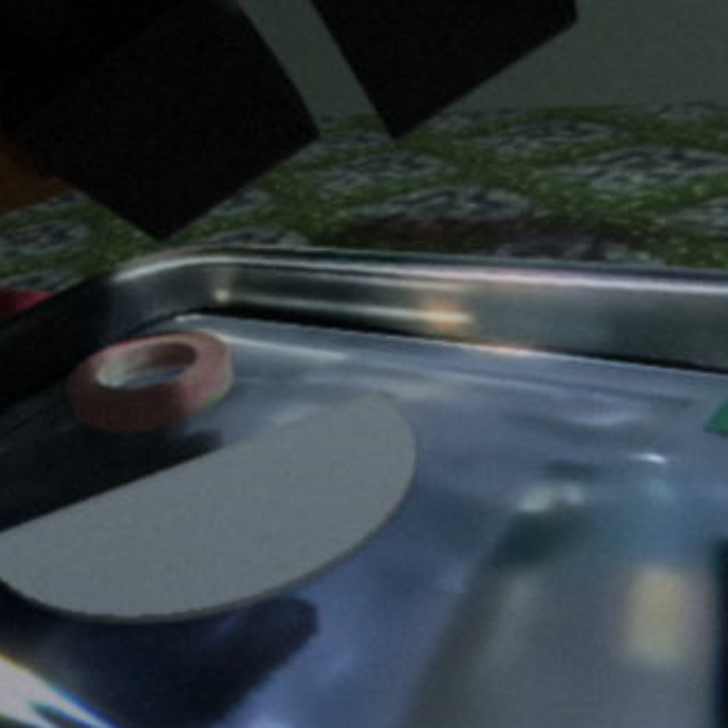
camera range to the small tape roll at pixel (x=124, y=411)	20 centimeters
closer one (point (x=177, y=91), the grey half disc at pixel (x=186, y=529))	Point (x=177, y=91)
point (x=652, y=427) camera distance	18 centimeters
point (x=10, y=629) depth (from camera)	14 centimeters
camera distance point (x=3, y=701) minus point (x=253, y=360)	-11 centimeters
